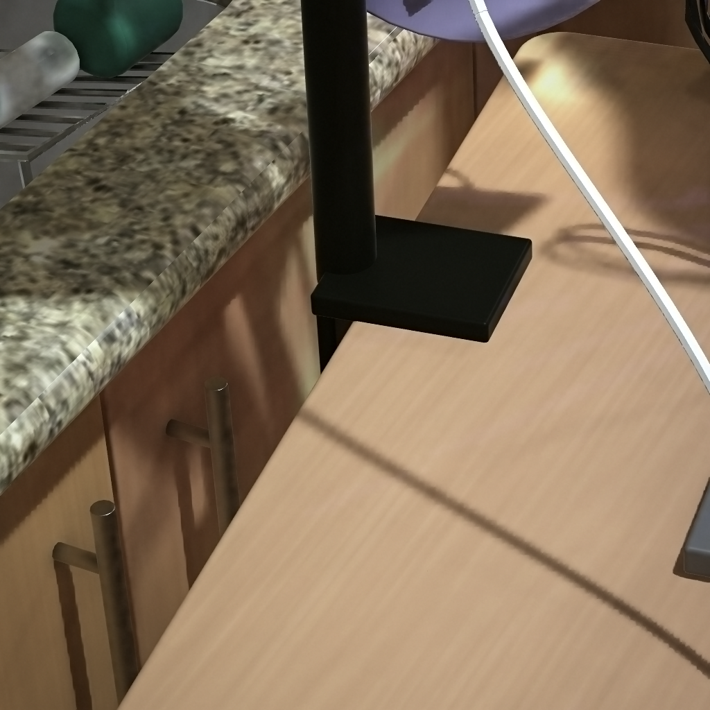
Input: The spot at pixel (14, 141) or the spot at pixel (631, 279): which one is farther away from the camera?
Output: Between the spot at pixel (631, 279) and the spot at pixel (14, 141), the one that lies farther from the camera is the spot at pixel (14, 141).
Input: The sink rack seen at (29, 157) or the spot at pixel (455, 399): which one is farther away from the camera?
Output: Between the spot at pixel (455, 399) and the sink rack seen at (29, 157), the one that lies farther from the camera is the sink rack seen at (29, 157).
Input: What depth does the camera see the spot at pixel (123, 136) at? A rough figure will do.
Output: The spot at pixel (123, 136) appears at a camera distance of 124 cm.
